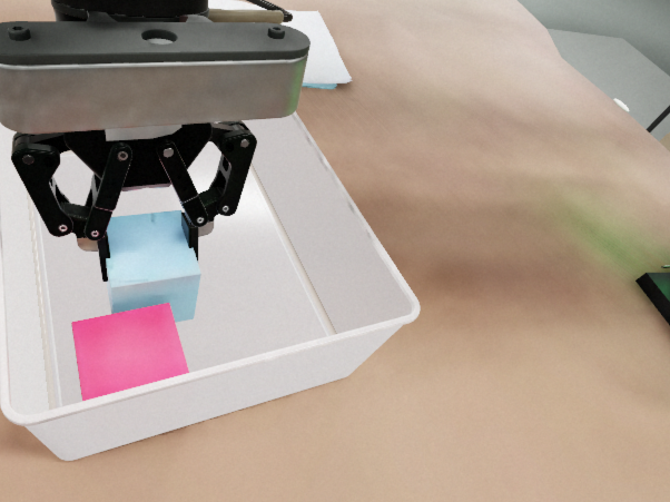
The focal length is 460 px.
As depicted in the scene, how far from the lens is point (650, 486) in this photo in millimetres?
400

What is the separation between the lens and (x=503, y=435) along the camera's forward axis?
386 mm

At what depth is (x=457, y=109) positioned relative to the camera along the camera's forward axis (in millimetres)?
713

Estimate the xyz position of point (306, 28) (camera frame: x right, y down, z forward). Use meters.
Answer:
(-0.053, -0.352, 0.739)

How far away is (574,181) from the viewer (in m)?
0.669

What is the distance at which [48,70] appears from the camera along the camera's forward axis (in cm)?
14.2

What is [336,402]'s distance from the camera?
35.7 cm

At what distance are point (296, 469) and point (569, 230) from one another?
439 millimetres

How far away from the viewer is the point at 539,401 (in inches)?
16.49

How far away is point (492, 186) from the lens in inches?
23.95

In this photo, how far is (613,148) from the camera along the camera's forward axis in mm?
762

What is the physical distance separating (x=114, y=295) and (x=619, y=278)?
526 millimetres

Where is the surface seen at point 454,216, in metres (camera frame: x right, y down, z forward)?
(0.127, -0.038, 0.548)

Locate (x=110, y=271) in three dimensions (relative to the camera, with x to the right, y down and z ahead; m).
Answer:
(-0.147, 0.013, 0.279)

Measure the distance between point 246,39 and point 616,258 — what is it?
0.538 meters

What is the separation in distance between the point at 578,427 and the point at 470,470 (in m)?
0.114
